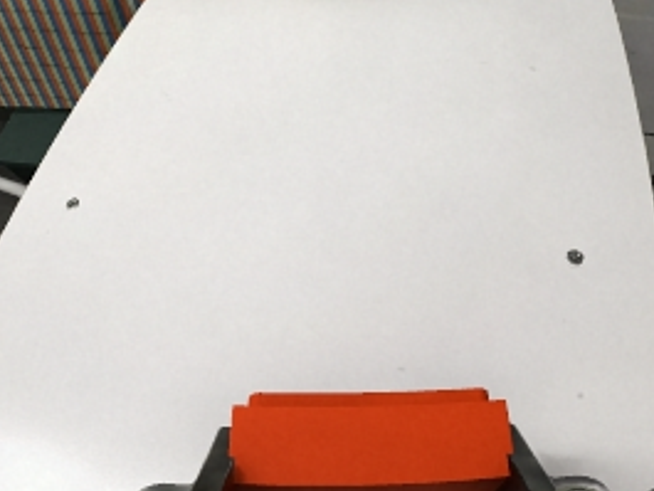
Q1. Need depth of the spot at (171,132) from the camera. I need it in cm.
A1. Around 29.0cm.

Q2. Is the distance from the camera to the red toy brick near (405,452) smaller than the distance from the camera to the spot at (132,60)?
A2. Yes.

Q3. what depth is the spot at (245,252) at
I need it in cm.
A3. It's about 24.5cm away.

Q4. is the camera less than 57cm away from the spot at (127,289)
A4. Yes.

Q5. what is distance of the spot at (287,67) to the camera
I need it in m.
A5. Estimated at 0.305m.

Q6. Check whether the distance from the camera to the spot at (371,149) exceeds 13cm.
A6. Yes.

